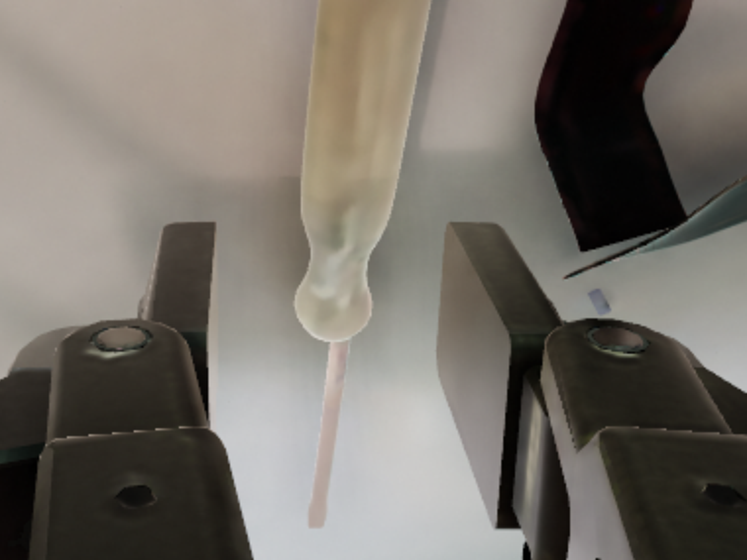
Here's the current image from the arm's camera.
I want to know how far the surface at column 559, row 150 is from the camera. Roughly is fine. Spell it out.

Thirteen centimetres

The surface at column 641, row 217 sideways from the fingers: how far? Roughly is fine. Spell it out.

Right: four centimetres

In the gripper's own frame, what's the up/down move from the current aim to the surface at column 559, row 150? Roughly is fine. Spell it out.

Up: two centimetres

